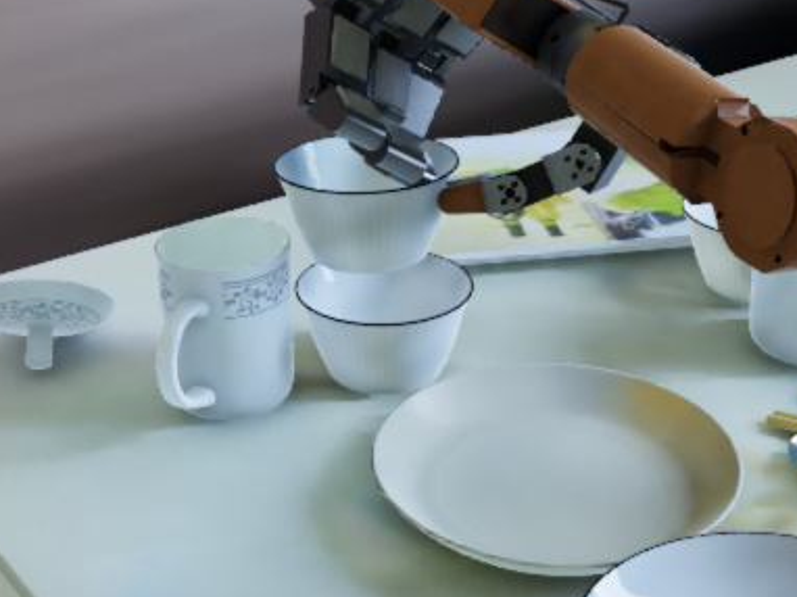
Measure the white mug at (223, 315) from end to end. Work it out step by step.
Actual size ≈ 12.5 cm
Edge pixels: (222, 217), (226, 419)
Size in the image = √((226 - 222)² + (419 - 217)²) = 202 px
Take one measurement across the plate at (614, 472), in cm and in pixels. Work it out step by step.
Actual size ≈ 19.3 cm
Edge pixels: (373, 469), (742, 469)
Size in the image = 742 - 373 = 369 px
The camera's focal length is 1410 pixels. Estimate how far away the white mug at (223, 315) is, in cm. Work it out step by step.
Depth = focal length × actual size / size in the image = 1410 × 12.5 / 202 = 87.3 cm
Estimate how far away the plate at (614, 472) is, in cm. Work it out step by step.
Depth = focal length × actual size / size in the image = 1410 × 19.3 / 369 = 73.7 cm
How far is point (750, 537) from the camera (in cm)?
67.2
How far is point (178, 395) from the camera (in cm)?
79.5
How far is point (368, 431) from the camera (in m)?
0.831
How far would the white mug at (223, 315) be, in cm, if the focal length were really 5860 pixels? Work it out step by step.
Depth = focal length × actual size / size in the image = 5860 × 12.5 / 202 = 362.6 cm
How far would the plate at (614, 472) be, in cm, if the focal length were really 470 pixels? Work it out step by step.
Depth = focal length × actual size / size in the image = 470 × 19.3 / 369 = 24.6 cm
